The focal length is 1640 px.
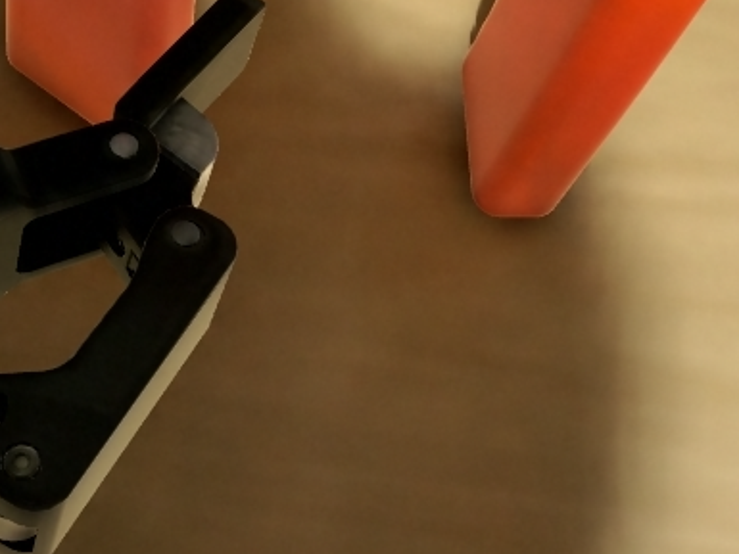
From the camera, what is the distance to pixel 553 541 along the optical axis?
0.360m

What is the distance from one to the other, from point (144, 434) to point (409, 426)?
0.058 metres

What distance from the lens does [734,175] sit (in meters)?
0.397

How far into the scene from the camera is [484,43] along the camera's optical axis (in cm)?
37.2

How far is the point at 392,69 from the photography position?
0.390 meters

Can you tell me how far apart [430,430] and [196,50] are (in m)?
0.116

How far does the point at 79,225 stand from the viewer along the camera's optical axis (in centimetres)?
28.5

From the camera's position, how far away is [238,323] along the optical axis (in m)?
0.363

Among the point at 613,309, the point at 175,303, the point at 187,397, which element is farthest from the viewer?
the point at 613,309

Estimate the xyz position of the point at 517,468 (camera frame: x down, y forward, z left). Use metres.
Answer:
(0.042, 0.364, -0.032)

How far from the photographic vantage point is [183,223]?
26.4 centimetres

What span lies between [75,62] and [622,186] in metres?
0.132

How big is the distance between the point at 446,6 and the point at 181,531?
14.3 centimetres

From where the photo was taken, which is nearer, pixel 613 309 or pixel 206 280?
pixel 206 280

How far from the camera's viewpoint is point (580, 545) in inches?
14.19

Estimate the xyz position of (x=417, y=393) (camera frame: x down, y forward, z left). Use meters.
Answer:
(0.026, 0.365, -0.010)

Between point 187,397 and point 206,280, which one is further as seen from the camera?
point 187,397
